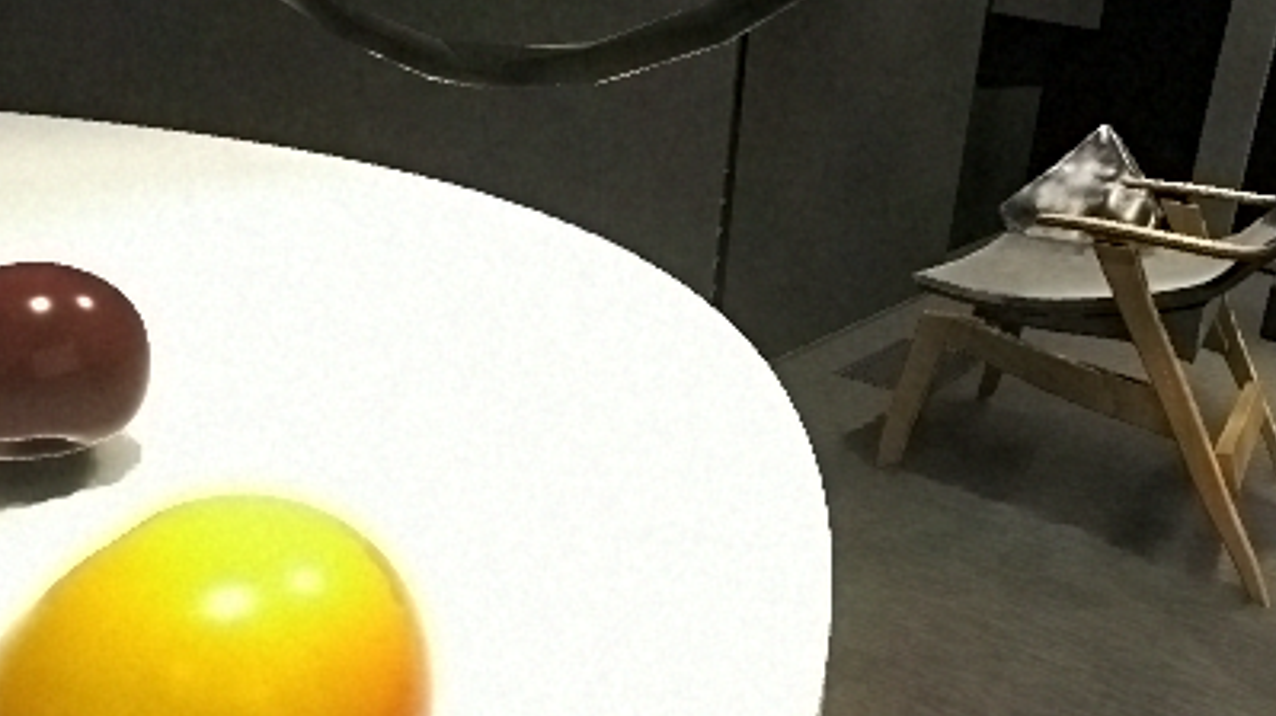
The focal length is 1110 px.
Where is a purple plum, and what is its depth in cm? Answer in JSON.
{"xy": [43, 334], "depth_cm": 25.6}
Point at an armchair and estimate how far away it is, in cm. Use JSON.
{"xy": [1120, 292], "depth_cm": 189.8}
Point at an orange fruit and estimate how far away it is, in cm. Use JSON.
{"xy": [174, 663], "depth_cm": 13.1}
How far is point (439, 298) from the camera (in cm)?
45.6
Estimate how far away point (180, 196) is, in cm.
59.4
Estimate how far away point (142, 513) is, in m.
0.262
